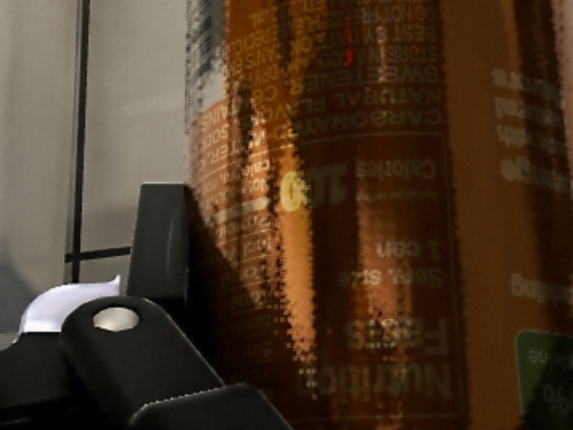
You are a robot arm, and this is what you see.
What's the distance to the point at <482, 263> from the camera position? 132 mm
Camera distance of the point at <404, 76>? 138 mm
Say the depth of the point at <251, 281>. 137 mm
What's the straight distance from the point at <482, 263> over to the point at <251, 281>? 27 mm
